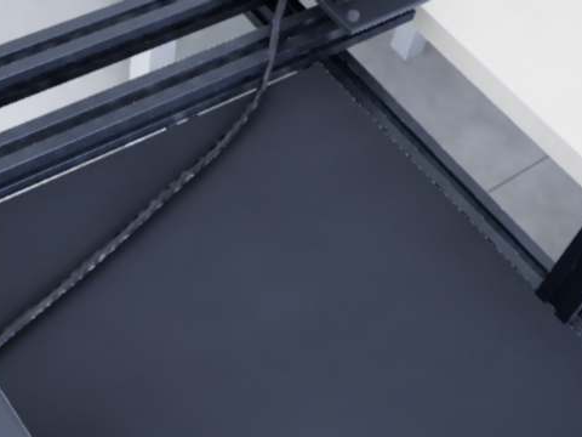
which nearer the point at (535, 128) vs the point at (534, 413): The point at (534, 413)
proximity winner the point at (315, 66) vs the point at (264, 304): The point at (264, 304)
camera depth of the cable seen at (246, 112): 75.5 cm
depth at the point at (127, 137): 72.9 cm
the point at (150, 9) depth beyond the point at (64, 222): 10.8 cm
